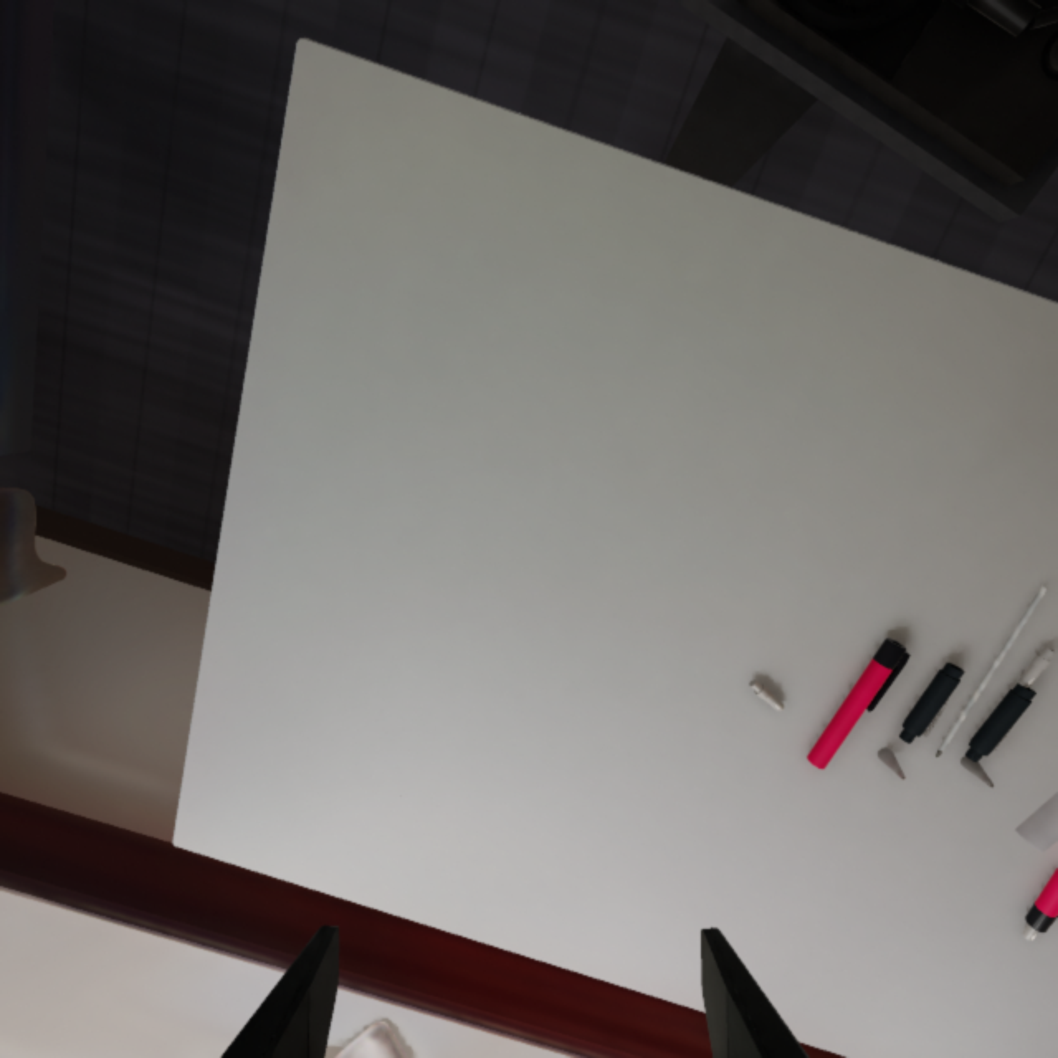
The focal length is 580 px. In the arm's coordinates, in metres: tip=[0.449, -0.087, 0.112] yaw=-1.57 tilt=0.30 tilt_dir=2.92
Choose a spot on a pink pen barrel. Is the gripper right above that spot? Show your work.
Pink pen barrel: pixel (881, 676)
Spot straight below the gripper: (554, 576)
Gap right in the image: about 0.167 m
Gap up in the image: about -0.046 m
Image right, in the arm's axes = (cos(yaw), sin(yaw)) = (cos(-1.57), sin(-1.57)) = (0.001, -1.000)
Image up, in the arm's axes = (-sin(yaw), cos(yaw)) = (1.000, 0.001)
Move = gap right * image right + gap up * image up = 0.167 * (0.001, -1.000) + (-0.046) * (1.000, 0.001) = (-0.046, -0.167) m
Goal = tip + move = (0.449, -0.087) + (-0.046, -0.167) = (0.403, -0.254) m
Length of the move = sqrt((-0.046)^2 + (-0.167)^2) = 0.173 m
Lined up (within 0.02 m)? 0.173 >= 0.02, so no
